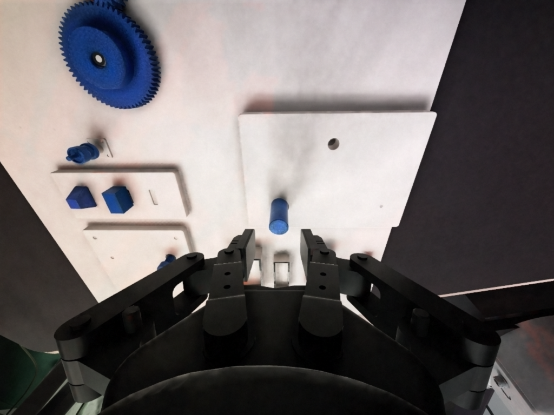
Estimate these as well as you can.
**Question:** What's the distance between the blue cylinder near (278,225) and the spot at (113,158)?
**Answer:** about 165 millimeters

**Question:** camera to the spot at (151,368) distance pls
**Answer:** about 53 millimeters

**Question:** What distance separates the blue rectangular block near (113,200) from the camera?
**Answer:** about 188 millimeters

